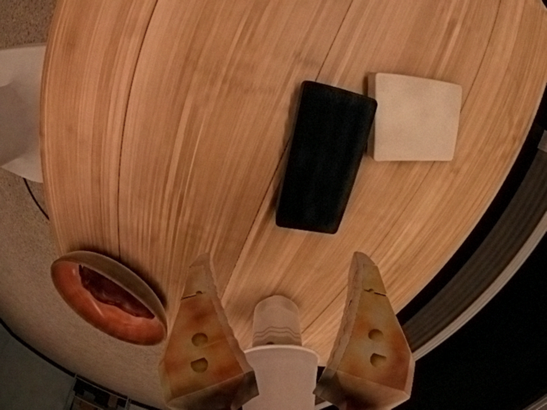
What's the depth of the orange bowl at x=99, y=313 in this frame?
a: 31 millimetres b: 319 millimetres c: 67 millimetres d: 146 millimetres
b: 319 millimetres
How far is the point at x=283, y=189 from the black flat box at x=320, y=186?
a: 54 millimetres b: 18 millimetres c: 31 millimetres d: 11 millimetres
c: 31 millimetres
What distance separates the orange bowl at x=99, y=313 from the cream square block at x=421, y=105?
a: 374 millimetres b: 546 millimetres
b: 546 millimetres
What's the camera's distance to the cream square block at x=421, y=105?
a: 95 millimetres b: 166 millimetres c: 290 millimetres d: 55 millimetres
b: 166 millimetres
Tell me how far it is between the point at x=398, y=109 and the point at x=157, y=281.
a: 681 millimetres b: 357 millimetres
b: 357 millimetres
Where along the depth axis is the black flat box at x=320, y=186, counting from the camera?
a: 1223 millimetres b: 667 millimetres c: 199 millimetres d: 364 millimetres
c: 199 millimetres
What's the spatial distance between the point at x=262, y=192 and the point at x=320, y=230?
a: 114 millimetres b: 67 millimetres c: 196 millimetres d: 335 millimetres
b: 67 millimetres
